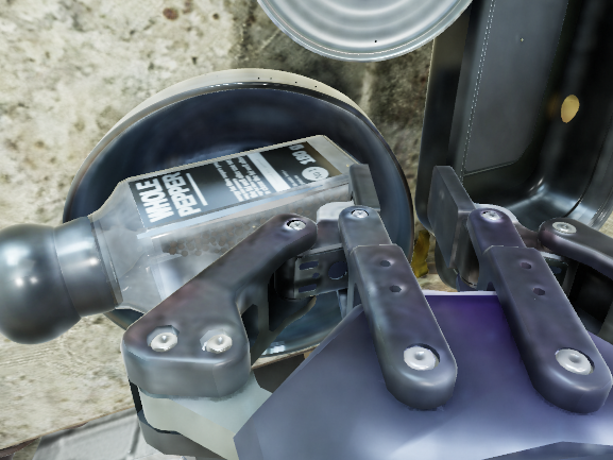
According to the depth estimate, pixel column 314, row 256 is 4.8 inches from the camera.
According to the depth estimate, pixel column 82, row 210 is 8.9 inches from the camera.
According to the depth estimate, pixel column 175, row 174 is 8.7 inches from the camera.
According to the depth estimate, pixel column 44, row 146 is 10.4 inches from the camera.
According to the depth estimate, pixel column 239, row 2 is 8.9 inches from the camera.
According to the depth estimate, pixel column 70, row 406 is 16.6 inches from the camera.
